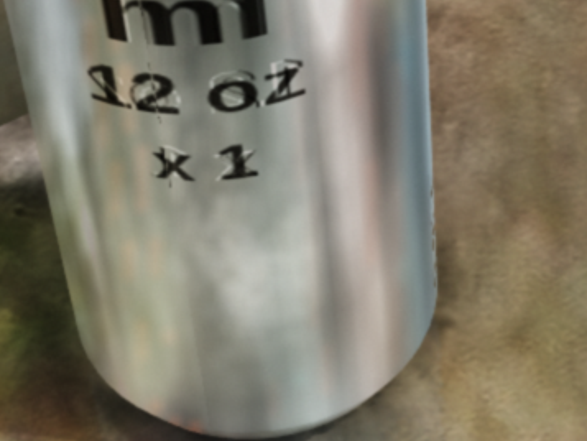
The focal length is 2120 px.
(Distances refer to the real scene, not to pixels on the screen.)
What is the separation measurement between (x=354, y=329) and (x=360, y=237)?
0.02 metres

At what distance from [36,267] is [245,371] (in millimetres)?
61

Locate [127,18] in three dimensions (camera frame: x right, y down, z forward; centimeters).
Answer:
(-2.0, -2.5, 26.0)

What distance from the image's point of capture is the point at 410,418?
323 millimetres

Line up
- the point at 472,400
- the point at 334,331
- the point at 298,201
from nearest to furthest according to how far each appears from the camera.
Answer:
the point at 298,201
the point at 334,331
the point at 472,400

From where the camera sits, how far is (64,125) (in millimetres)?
282

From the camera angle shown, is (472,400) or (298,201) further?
(472,400)

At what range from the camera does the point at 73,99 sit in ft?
0.91

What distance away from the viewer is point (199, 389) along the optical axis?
30.9 cm

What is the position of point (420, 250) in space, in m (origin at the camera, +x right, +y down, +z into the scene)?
(0.019, 0.004, 0.312)

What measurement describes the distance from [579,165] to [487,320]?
38 millimetres

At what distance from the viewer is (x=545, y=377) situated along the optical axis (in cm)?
32.7

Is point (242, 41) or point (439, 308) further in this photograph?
point (439, 308)

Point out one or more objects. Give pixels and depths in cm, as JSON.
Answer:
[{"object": "silver canister", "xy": [232, 68], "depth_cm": 26.4}]

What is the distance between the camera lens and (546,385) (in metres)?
0.33

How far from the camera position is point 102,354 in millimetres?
318

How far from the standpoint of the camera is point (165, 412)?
12.45 inches

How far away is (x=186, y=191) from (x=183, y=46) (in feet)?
0.08
